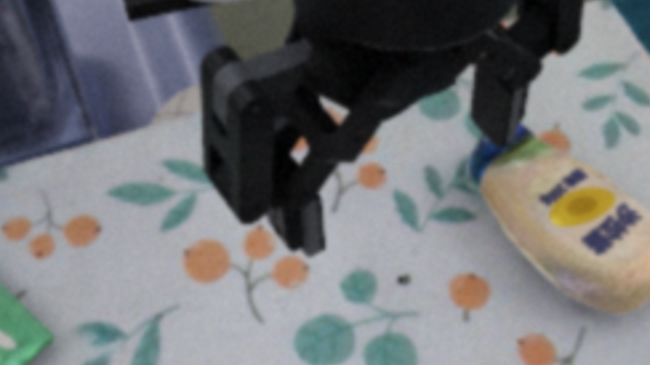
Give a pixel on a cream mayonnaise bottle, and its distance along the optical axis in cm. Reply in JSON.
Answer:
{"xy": [558, 214], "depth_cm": 58.1}

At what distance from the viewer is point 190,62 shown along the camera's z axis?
3.831 feet

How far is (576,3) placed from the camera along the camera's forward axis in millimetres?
358

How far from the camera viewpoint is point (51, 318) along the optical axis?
0.602 m

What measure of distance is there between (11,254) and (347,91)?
37.0 cm

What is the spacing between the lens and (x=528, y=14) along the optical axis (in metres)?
0.379

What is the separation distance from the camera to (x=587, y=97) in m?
0.683

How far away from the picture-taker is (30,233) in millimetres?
636

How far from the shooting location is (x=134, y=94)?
46.06 inches

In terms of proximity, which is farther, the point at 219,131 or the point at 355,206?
the point at 355,206

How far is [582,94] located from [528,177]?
118 millimetres

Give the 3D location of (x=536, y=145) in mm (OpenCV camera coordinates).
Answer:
(130, -23, 613)

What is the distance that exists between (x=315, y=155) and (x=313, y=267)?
0.935ft

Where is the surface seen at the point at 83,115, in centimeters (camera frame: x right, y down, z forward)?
(-20.4, -5.7, 88.3)

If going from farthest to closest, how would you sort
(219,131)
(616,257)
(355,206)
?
1. (355,206)
2. (616,257)
3. (219,131)

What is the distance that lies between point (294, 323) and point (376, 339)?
4.9 centimetres

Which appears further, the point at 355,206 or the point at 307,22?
the point at 355,206

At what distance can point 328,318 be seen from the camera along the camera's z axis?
594mm
